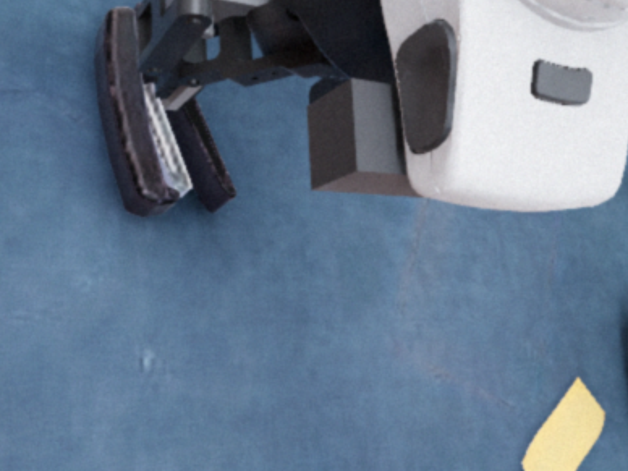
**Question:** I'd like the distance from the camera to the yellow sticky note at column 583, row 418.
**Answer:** 54.0 centimeters.

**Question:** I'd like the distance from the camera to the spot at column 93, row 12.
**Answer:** 44.2 centimeters.

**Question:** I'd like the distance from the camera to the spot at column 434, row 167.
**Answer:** 18.6 centimeters.

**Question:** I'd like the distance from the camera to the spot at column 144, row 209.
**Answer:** 40.3 centimeters.

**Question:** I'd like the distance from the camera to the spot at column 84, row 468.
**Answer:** 36.4 centimeters.

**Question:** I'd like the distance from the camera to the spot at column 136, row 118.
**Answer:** 40.2 centimeters.

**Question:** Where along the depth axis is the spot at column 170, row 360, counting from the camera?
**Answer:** 40.2 centimeters.

